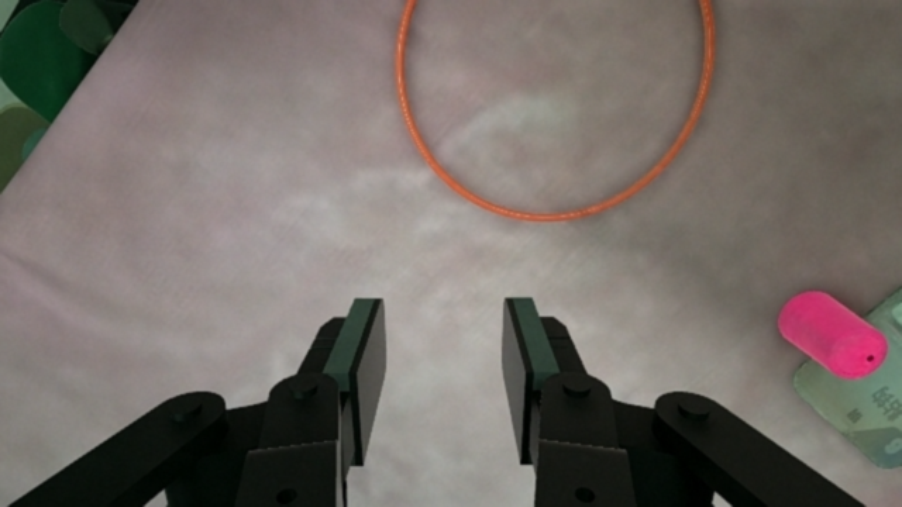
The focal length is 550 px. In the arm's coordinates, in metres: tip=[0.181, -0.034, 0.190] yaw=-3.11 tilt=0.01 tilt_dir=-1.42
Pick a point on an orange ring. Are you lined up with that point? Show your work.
Orange ring: at (402, 97)
Where the gripper would land: (447, 199)
Gap right in the image ≈ -0.020 m
Gap up in the image ≈ 0.050 m
Image right, in the arm's axes = (cos(yaw), sin(yaw)) = (cos(-3.11), sin(-3.11)) = (-1.000, -0.032)
Image up, in the arm's axes = (-sin(yaw), cos(yaw)) = (0.032, -1.000)
Move = gap right × image right + gap up × image up = -0.020 × (-1.000, -0.032) + 0.050 × (0.032, -1.000) = (0.022, -0.049) m
Goal = tip + move = (0.181, -0.034) + (0.022, -0.049) = (0.203, -0.083) m
Distance to move = √(0.022² + (-0.049)²) = 0.054 m
Lined up (within 0.02 m)? 0.054 ≥ 0.02, so no
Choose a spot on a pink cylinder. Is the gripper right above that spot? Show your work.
Pink cylinder: at (847, 357)
Where the gripper would land: (447, 199)
Gap right in the image ≈ 0.190 m
Gap up in the image ≈ -0.066 m
Image right, in the arm's axes = (cos(yaw), sin(yaw)) = (cos(-3.11), sin(-3.11)) = (-1.000, -0.032)
Image up, in the arm's axes = (-sin(yaw), cos(yaw)) = (0.032, -1.000)
Move = gap right × image right + gap up × image up = 0.190 × (-1.000, -0.032) + (-0.066) × (0.032, -1.000) = (-0.192, 0.060) m
Goal = tip + move = (0.181, -0.034) + (-0.192, 0.060) = (-0.011, 0.026) m
Distance to move = √((-0.192)² + 0.060²) = 0.201 m
Lined up (within 0.02 m)? 0.201 ≥ 0.02, so no
